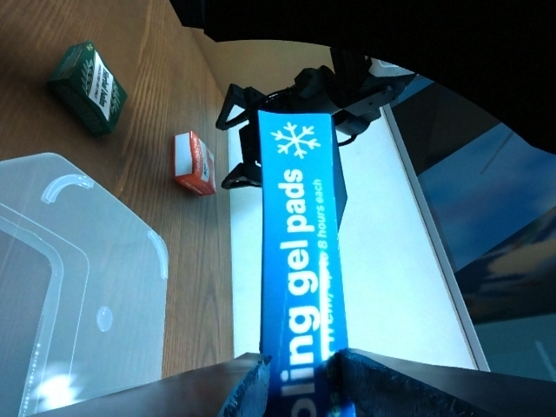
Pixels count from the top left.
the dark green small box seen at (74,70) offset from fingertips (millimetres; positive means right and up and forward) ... -178, 143, 223
